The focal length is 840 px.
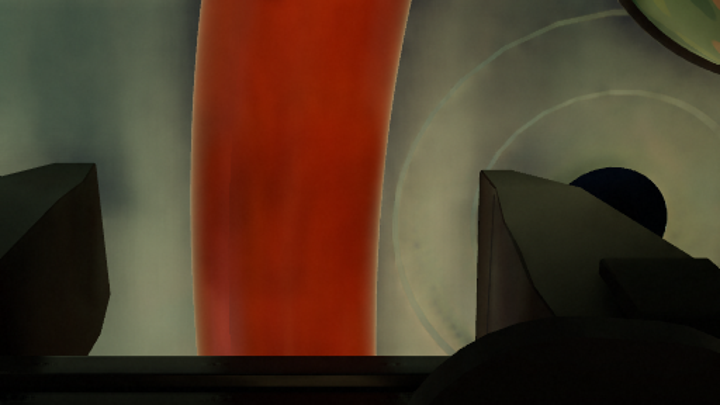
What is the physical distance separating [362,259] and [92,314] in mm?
36

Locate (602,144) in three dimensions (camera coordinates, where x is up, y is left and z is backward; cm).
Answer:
(0.9, -3.7, -12.9)

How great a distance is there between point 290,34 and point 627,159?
62mm

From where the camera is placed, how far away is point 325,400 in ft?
0.236

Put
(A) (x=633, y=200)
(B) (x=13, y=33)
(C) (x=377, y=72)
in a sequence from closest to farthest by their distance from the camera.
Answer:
(C) (x=377, y=72), (B) (x=13, y=33), (A) (x=633, y=200)

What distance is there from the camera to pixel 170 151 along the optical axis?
12.7 cm

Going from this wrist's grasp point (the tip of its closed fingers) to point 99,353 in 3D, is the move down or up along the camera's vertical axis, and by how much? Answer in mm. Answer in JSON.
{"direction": "down", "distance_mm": 18}

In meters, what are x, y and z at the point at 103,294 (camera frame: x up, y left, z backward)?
(-0.013, 0.035, -0.115)

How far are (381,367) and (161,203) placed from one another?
64 mm

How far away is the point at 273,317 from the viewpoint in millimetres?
106

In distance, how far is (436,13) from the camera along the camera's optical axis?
0.394ft

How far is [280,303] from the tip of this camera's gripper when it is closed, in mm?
13

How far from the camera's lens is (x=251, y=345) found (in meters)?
0.108

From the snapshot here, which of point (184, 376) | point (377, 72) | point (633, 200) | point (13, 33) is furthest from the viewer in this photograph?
point (633, 200)

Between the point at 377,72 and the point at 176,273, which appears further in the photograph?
the point at 176,273

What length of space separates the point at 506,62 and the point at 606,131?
0.019 m

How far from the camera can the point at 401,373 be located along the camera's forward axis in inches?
3.00

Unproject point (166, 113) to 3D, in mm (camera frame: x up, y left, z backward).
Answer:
(13, 29, -125)

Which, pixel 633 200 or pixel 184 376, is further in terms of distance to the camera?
pixel 633 200

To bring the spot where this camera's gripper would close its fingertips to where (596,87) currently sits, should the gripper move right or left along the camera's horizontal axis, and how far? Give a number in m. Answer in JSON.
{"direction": "right", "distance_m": 0.044}

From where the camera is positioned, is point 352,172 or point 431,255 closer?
point 352,172

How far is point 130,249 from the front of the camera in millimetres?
132

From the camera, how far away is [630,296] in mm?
70

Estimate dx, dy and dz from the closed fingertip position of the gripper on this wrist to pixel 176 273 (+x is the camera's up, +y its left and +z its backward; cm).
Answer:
(-0.5, 2.0, -1.7)

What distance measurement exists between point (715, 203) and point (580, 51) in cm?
3.4

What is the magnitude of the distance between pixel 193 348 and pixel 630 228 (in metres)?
0.077

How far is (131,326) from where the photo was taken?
13.7 centimetres
